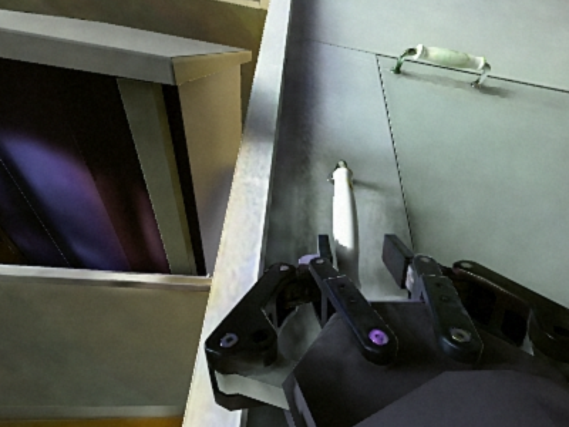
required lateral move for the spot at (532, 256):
right
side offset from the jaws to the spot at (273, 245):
left 2.4 in
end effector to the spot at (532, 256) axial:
1.8 in
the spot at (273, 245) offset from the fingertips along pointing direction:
0.6 in
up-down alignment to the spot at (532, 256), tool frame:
down 1.3 in
